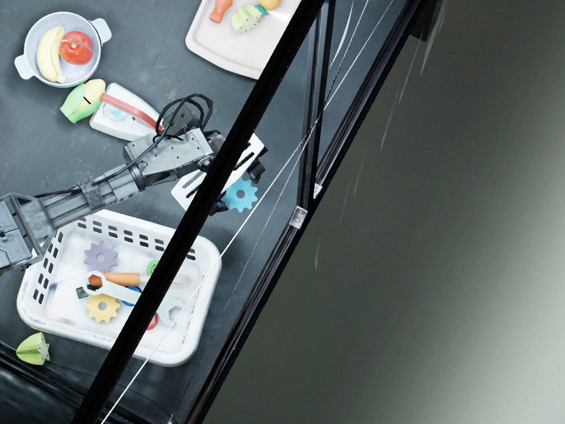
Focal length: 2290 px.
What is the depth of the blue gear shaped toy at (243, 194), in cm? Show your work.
Physical span ≈ 4.8 cm
Opposite edges: (229, 208), (252, 187)
Span in pixels = √((252 - 229)² + (208 - 187)²) = 31 px
Depth = focal length × physical span / span in pixels = 2290 × 4.8 / 31 = 354.6 cm
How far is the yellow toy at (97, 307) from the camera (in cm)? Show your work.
Physical span ≈ 4.9 cm
Opposite edges: (86, 304), (116, 313)
Span in pixels = √((116 - 86)² + (313 - 304)²) = 31 px
Depth = focal length × physical span / span in pixels = 2290 × 4.9 / 31 = 362.0 cm
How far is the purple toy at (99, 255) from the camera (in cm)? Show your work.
Physical span ≈ 4.7 cm
Opposite edges: (86, 255), (116, 257)
Span in pixels = √((116 - 86)² + (257 - 255)²) = 30 px
Depth = focal length × physical span / span in pixels = 2290 × 4.7 / 30 = 358.8 cm
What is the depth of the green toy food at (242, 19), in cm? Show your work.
Physical span ≈ 4.7 cm
Opposite edges: (233, 26), (258, 9)
Span in pixels = √((258 - 233)² + (26 - 9)²) = 30 px
Depth = focal length × physical span / span in pixels = 2290 × 4.7 / 30 = 358.8 cm
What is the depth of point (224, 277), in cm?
356.0
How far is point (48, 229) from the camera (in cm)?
317.0
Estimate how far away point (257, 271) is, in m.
3.563
